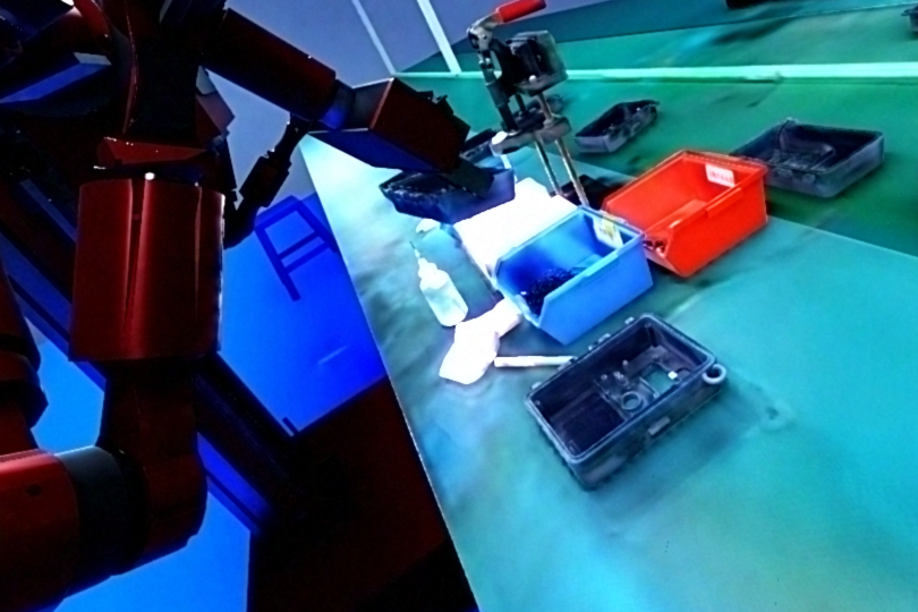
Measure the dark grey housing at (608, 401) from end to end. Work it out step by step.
True size ~ 13.8 cm
Edge pixels: (553, 443), (692, 338)
Size in pixels = sqrt((692 - 553)**2 + (443 - 338)**2) = 174 px
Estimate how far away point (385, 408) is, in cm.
123.6
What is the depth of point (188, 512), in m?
0.282
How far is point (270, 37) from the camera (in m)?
0.390
